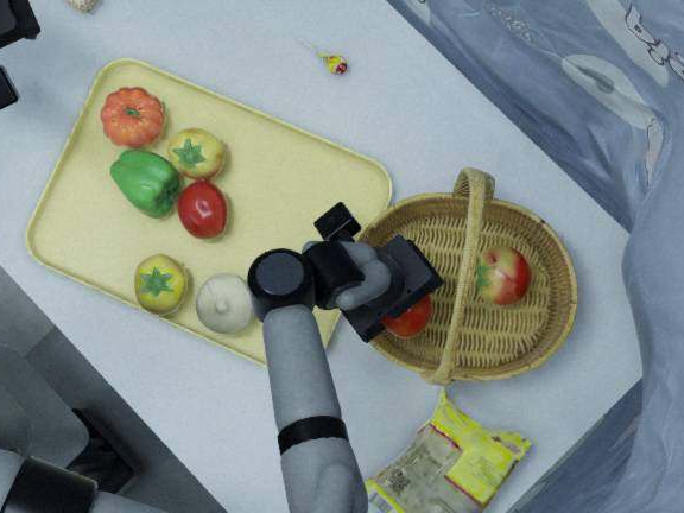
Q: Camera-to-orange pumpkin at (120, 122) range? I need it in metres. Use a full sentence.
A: The orange pumpkin at (120, 122) lies at roughly 1.40 metres from the camera.
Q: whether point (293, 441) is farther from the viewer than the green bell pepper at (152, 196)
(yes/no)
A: no
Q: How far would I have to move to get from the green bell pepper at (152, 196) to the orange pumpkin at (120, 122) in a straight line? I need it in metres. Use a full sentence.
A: The distance from the green bell pepper at (152, 196) to the orange pumpkin at (120, 122) is 0.11 metres.
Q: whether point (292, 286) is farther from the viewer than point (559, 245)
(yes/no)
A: no
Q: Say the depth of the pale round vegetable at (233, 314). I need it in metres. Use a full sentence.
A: The pale round vegetable at (233, 314) lies at roughly 1.36 metres from the camera.
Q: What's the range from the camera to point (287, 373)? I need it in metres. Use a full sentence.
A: Point (287, 373) lies at roughly 1.01 metres from the camera.
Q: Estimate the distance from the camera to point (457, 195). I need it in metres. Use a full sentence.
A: In camera coordinates, point (457, 195) has a depth of 1.34 metres.
